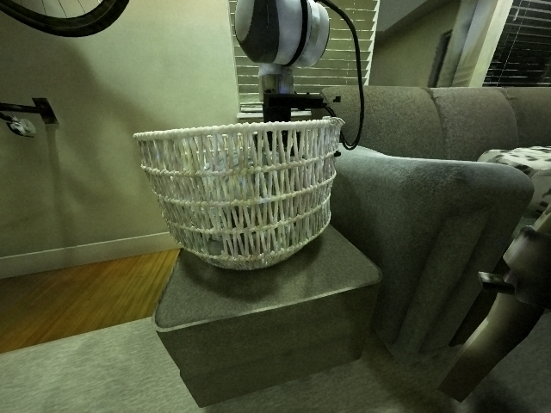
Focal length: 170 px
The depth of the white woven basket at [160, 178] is 324 mm.
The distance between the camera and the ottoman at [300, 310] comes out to 357 mm.
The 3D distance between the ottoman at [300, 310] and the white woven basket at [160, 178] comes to 377 mm.
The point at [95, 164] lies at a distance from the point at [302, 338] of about 1289 mm.
